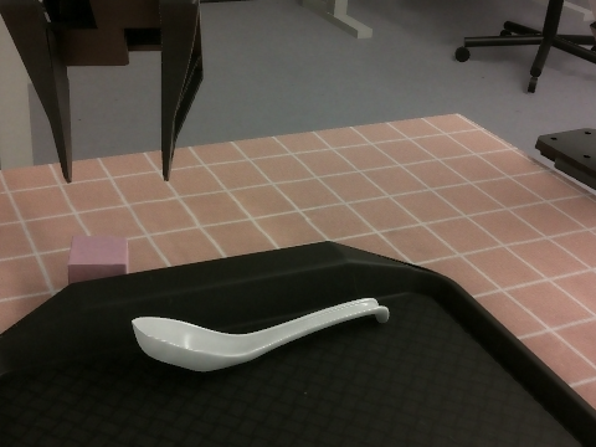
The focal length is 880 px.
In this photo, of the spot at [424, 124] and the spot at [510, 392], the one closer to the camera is the spot at [510, 392].
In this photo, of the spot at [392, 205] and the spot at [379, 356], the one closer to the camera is the spot at [379, 356].
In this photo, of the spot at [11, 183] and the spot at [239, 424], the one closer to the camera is the spot at [239, 424].
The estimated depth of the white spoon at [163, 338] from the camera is 47.7 centimetres.
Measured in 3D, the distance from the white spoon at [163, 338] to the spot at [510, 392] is 19.2 centimetres.
